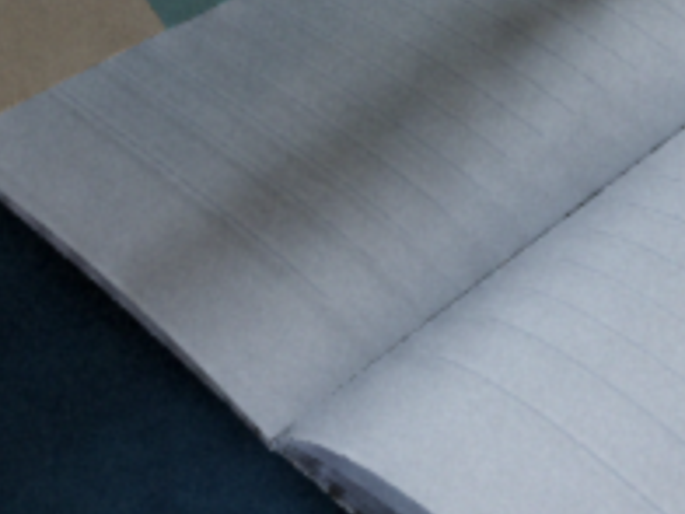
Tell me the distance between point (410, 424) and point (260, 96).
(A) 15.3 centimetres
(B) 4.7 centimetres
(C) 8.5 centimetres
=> C
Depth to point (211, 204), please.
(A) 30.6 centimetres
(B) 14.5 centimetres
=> A
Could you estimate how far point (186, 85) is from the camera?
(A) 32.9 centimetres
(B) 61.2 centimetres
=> A
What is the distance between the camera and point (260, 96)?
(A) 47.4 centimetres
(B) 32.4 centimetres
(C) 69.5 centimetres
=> B
